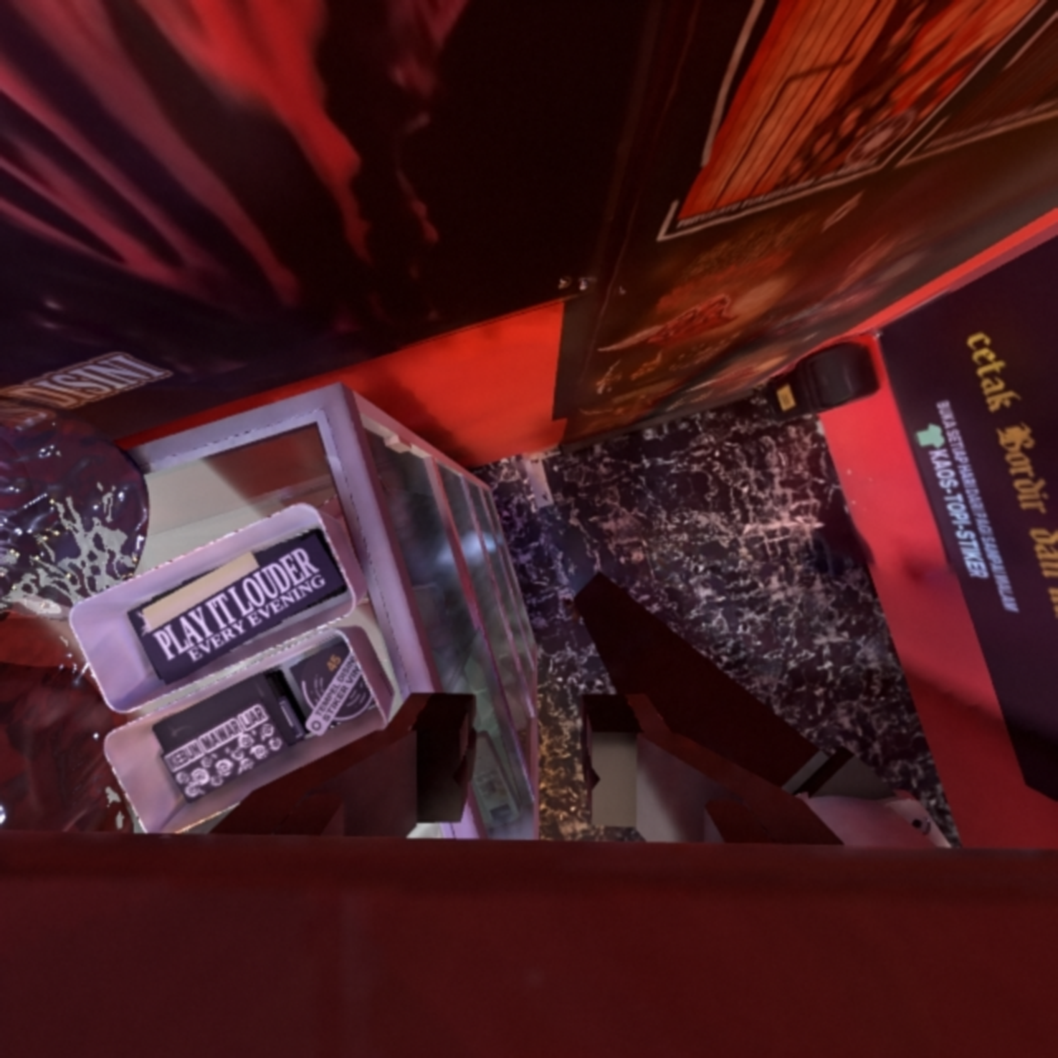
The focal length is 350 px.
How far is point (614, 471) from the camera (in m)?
1.26
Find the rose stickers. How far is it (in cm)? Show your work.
Position in the image: (210, 756)
Edge pixels: (210, 725), (238, 776)
Span in pixels = √((238 − 210)² + (776 − 725)²) = 58 px
Physical span ≈ 4.5 cm
Depth = focal length × physical span ÷ span in pixels = 350 × 4.5 ÷ 58 = 27.2 cm
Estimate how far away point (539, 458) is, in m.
1.26
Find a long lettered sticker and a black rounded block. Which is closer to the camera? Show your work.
Long lettered sticker: pixel (273, 604), depth ≈ 26.7 cm
Black rounded block: pixel (848, 374), depth ≈ 96.1 cm
Comparison: 26.7 < 96.1
Closer to the camera: long lettered sticker
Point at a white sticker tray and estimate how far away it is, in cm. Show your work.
Position in the image: (106, 620)
Edge pixels: (89, 664), (350, 547)
Span in pixels = √((350 − 89)² + (664 − 547)²) = 286 px
Physical span ≈ 20.2 cm
Depth = focal length × physical span ÷ span in pixels = 350 × 20.2 ÷ 286 = 24.7 cm
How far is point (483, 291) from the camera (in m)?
0.35
